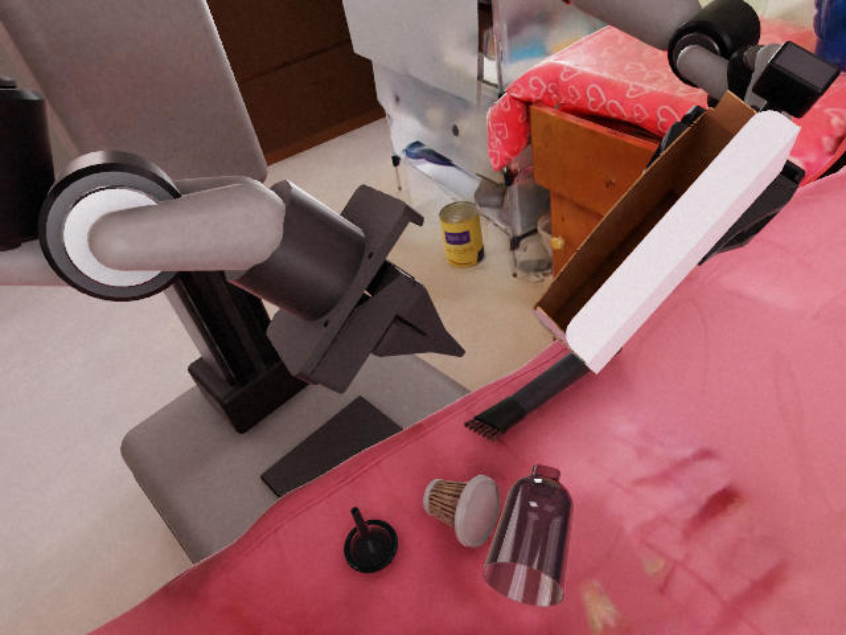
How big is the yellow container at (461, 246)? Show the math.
Actual size ~ 16.8 cm
Endpoints: (456, 201), (467, 268)
Size in the image = sqrt((467 - 456)**2 + (268 - 201)**2) = 68 px
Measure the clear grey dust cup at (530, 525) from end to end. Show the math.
Actual size ~ 9.5 cm
Endpoints: (521, 603), (538, 464)
Size in the image = sqrt((538 - 521)**2 + (603 - 464)**2) = 140 px
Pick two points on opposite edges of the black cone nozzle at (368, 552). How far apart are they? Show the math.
Actual size ~ 4.1 cm
Endpoints: (365, 573), (375, 519)
Size in the image = sqrt((375 - 365)**2 + (573 - 519)**2) = 55 px
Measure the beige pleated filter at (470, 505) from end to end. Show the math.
Actual size ~ 5.2 cm
Endpoints: (441, 479), (494, 527)
Size in the image = sqrt((494 - 441)**2 + (527 - 479)**2) = 72 px
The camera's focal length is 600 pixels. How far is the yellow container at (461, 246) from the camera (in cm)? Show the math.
Distance from the camera = focal length * actual size / size in the image = 600 * 16.8 / 68 = 148.2 cm
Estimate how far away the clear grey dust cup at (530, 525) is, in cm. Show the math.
Distance from the camera = focal length * actual size / size in the image = 600 * 9.5 / 140 = 40.7 cm
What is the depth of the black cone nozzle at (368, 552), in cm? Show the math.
Distance from the camera = focal length * actual size / size in the image = 600 * 4.1 / 55 = 44.7 cm
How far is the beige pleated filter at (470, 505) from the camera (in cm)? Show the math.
Distance from the camera = focal length * actual size / size in the image = 600 * 5.2 / 72 = 43.3 cm
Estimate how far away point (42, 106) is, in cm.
23.3
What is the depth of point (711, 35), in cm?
53.6
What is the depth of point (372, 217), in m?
0.311
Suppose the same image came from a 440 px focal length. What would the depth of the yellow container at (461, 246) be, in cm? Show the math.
Distance from the camera = focal length * actual size / size in the image = 440 * 16.8 / 68 = 108.7 cm
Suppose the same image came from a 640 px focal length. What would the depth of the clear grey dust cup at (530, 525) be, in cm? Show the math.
Distance from the camera = focal length * actual size / size in the image = 640 * 9.5 / 140 = 43.4 cm
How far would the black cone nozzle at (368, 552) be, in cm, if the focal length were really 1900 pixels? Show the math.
Distance from the camera = focal length * actual size / size in the image = 1900 * 4.1 / 55 = 141.6 cm
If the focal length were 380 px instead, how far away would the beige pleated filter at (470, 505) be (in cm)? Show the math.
Distance from the camera = focal length * actual size / size in the image = 380 * 5.2 / 72 = 27.4 cm
